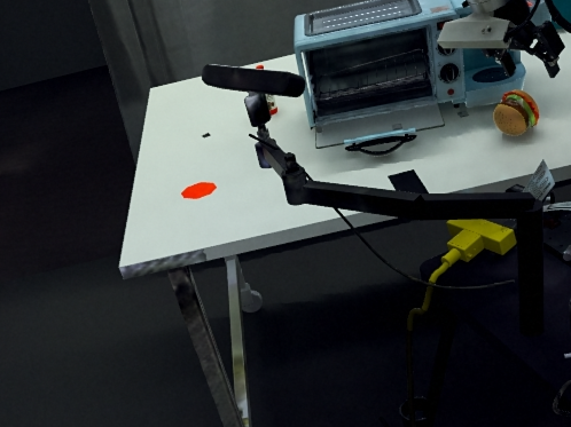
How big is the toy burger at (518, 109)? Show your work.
Physical size ≈ 7.8 cm
Opposite edges: (496, 125), (533, 99)
Size in the image = √((533 − 496)² + (125 − 99)²) = 45 px
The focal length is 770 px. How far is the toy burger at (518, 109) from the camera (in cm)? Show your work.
Distance from the camera = focal length × physical size ÷ size in the image = 770 × 7.8 ÷ 45 = 133.5 cm
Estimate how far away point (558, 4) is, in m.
1.78
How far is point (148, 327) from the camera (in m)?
2.56
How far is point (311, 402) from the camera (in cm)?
211.3
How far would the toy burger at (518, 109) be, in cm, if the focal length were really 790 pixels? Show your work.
Distance from the camera = focal length × physical size ÷ size in the image = 790 × 7.8 ÷ 45 = 136.9 cm
